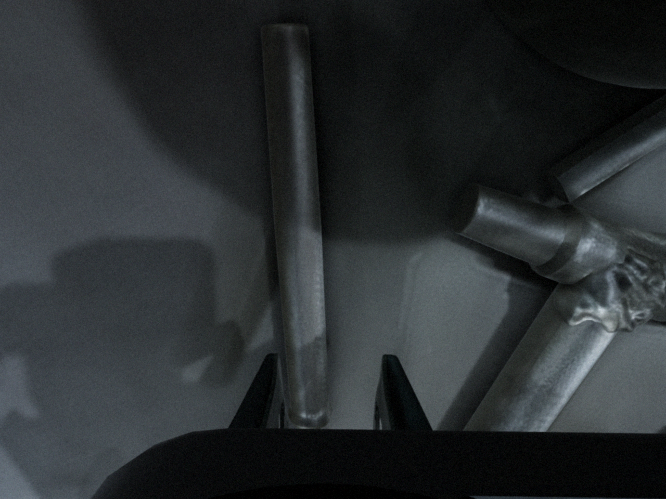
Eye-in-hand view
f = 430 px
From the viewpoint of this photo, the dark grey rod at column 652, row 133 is one hundred thirty-seven millimetres away.
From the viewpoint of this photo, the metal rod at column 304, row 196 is one hundred thirty millimetres away.
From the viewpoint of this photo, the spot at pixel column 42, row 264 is one hundred forty-six millimetres away.
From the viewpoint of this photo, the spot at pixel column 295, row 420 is one hundred sixty millimetres away.
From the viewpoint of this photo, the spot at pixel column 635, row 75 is one hundred sixteen millimetres away.
